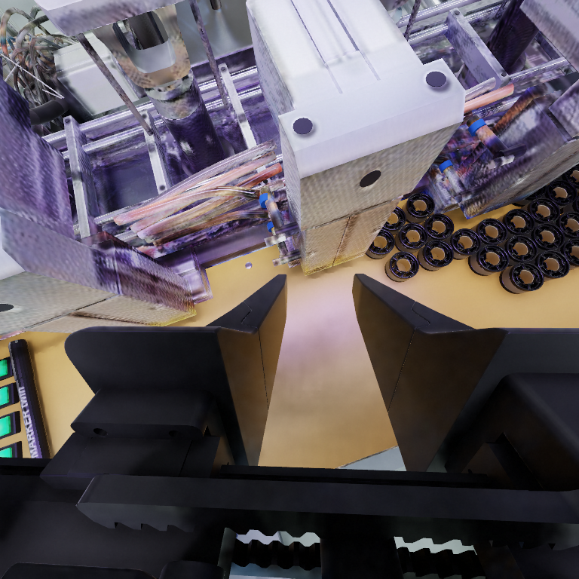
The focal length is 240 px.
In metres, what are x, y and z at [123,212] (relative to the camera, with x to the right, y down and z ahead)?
(-0.146, -0.068, 0.207)

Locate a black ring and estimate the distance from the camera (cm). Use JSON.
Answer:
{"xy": [559, 187], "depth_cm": 22.1}

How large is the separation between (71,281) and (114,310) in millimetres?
48

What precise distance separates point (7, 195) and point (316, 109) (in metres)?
0.12

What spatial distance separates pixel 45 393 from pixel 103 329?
280mm

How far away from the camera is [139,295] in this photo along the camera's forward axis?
0.446ft

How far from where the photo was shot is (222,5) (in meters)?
0.38

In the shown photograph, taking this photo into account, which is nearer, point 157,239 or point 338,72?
point 338,72

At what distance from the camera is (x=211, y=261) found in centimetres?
22.5

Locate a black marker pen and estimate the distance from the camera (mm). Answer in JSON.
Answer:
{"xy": [25, 362], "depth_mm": 217}

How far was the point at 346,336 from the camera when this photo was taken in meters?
0.21

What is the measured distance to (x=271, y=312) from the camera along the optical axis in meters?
0.08

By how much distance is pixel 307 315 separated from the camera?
22.1 cm

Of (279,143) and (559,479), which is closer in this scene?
(559,479)

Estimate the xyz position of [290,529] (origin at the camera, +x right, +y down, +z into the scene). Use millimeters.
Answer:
(0, 33, 32)

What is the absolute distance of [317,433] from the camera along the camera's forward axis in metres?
0.20

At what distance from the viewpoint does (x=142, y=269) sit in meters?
0.15

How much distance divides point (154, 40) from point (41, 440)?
48.2 cm

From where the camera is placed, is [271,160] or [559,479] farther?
[271,160]
